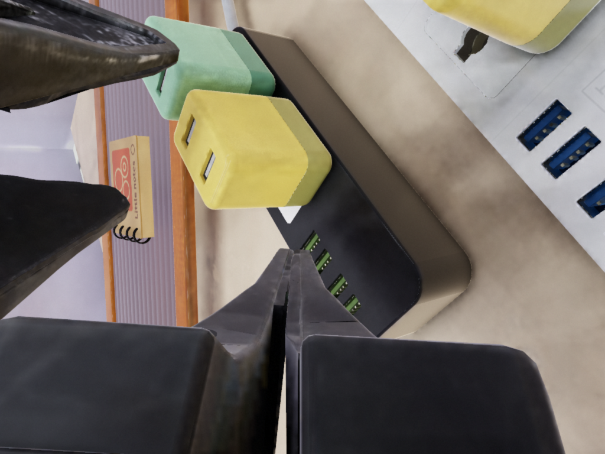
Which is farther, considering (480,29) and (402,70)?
(402,70)

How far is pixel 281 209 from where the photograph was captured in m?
0.196

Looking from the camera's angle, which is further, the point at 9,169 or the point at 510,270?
the point at 9,169

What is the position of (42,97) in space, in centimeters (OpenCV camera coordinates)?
(-5.3, -2.7, 9.1)

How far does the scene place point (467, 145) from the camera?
159 millimetres

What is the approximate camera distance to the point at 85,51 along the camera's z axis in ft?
0.303

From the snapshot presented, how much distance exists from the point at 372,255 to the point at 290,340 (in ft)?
0.273

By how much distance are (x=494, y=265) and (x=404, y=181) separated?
47mm

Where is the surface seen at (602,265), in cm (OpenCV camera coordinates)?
(7.0, 0.9, 10.2)

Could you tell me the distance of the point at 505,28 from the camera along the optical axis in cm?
9.0

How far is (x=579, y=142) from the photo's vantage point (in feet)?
0.346

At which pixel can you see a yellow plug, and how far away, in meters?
(234,140), 0.144 meters

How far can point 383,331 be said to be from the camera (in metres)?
0.156

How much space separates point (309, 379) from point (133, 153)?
1.062ft

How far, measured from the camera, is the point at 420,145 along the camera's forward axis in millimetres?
174

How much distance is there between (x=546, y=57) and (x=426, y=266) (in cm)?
6.9

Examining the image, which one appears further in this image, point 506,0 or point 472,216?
point 472,216

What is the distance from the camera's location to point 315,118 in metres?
0.180

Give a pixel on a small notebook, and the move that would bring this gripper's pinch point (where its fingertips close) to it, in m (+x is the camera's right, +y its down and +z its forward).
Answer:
(140, 214), offset (-0.117, -0.014, 0.179)
